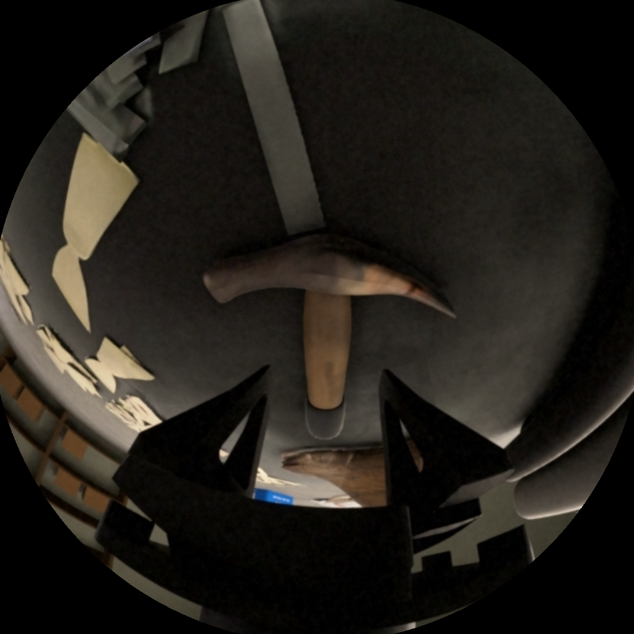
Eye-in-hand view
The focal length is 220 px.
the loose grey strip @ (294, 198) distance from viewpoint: 91 mm.
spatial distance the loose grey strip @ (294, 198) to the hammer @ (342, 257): 36 mm.
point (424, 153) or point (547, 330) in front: Point (424, 153).
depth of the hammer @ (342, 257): 86 mm.
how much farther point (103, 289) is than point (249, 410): 52 mm.
